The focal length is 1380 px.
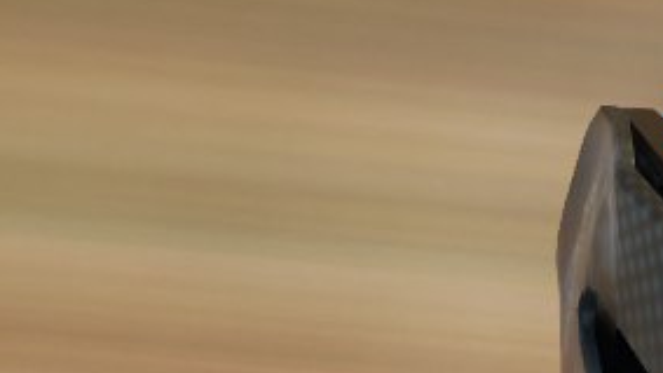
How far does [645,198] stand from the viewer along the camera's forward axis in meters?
0.08

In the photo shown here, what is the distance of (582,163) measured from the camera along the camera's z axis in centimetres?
9.4

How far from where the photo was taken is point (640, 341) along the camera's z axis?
0.08 meters

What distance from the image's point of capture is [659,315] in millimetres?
75

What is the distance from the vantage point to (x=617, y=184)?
80 millimetres
